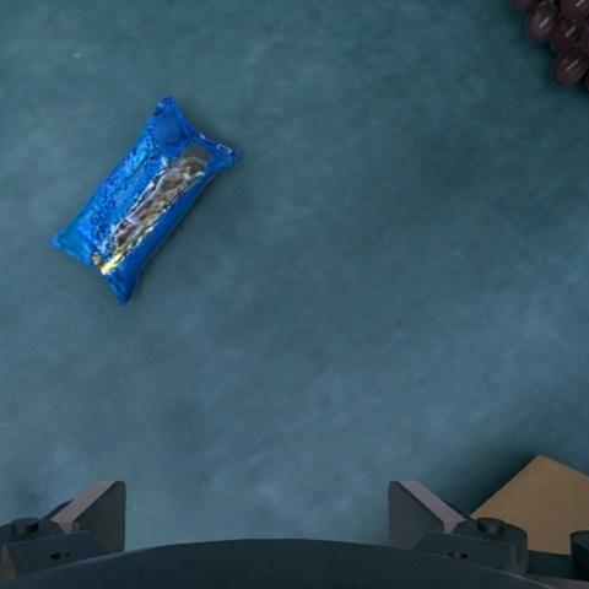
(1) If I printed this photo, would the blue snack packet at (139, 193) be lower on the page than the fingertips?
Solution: no
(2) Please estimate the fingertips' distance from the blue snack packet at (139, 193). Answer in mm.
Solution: 211
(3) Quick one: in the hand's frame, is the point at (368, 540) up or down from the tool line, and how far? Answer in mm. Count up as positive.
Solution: -66
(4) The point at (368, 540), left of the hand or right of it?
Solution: right
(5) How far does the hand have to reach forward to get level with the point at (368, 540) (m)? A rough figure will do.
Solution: 0.17
